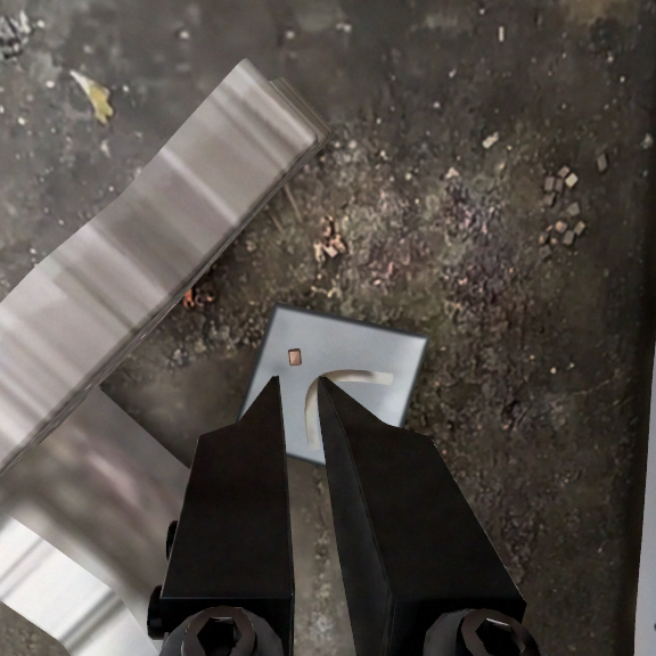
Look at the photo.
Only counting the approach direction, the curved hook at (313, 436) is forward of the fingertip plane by 0.3 in.
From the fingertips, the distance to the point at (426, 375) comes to 1.5 in.
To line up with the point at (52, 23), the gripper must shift left.
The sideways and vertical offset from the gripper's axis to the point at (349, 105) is 0.5 in right and 2.3 in up.
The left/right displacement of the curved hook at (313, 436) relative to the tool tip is 0.2 in right.
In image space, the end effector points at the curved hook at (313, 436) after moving down.
